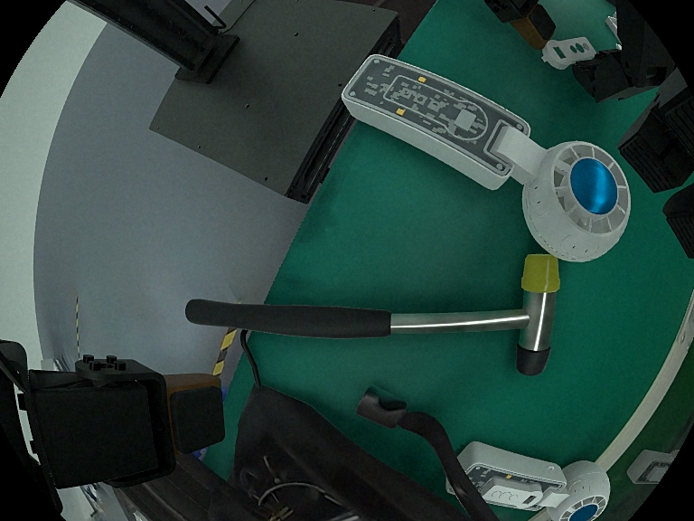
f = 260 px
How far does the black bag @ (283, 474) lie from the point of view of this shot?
The depth at the black bag @ (283, 474) is 149 millimeters.

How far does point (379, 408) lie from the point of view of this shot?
The depth at point (379, 408) is 156 millimeters.

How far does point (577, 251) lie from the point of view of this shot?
The depth at point (577, 251) is 89 millimeters.

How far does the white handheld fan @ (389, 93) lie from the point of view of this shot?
The depth at the white handheld fan @ (389, 93) is 122 millimeters.

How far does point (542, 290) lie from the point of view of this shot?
The depth at point (542, 290) is 114 millimeters.

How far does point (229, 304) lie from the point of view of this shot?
The depth at point (229, 304) is 169 millimeters.

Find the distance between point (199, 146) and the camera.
Point (199, 146) appears at a camera distance of 557 millimeters.

